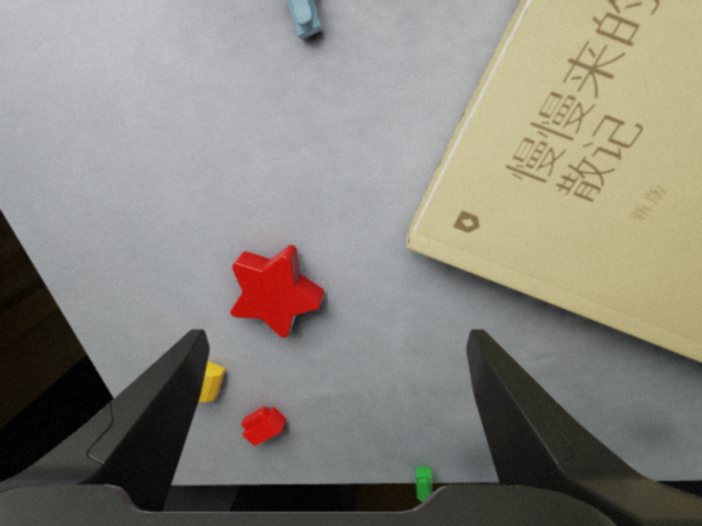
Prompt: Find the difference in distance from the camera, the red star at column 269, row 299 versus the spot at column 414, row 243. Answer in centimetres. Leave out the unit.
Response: 4.6

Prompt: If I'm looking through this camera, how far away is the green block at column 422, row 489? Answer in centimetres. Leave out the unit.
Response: 33.5

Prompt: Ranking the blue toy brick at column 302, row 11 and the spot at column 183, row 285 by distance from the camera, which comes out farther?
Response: spot at column 183, row 285

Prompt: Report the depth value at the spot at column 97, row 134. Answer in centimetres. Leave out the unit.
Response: 25.6

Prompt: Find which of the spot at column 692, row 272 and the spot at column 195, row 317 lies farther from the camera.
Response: spot at column 195, row 317

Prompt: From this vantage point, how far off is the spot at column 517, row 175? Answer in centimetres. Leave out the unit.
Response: 19.9

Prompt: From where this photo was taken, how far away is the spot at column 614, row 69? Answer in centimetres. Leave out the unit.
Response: 17.4

